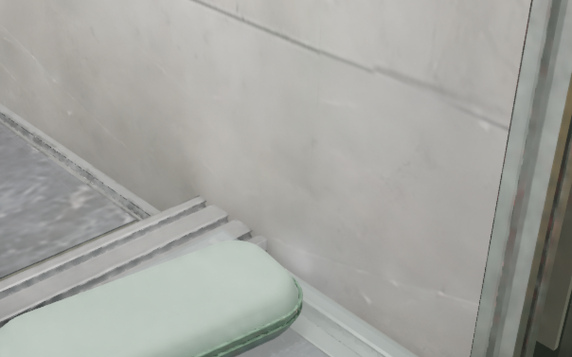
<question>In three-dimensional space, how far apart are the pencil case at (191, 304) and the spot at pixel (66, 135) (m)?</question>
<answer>0.403 m.</answer>
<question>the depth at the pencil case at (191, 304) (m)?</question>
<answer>0.525 m.</answer>
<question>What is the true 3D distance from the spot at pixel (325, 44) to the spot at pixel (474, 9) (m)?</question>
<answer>0.123 m.</answer>
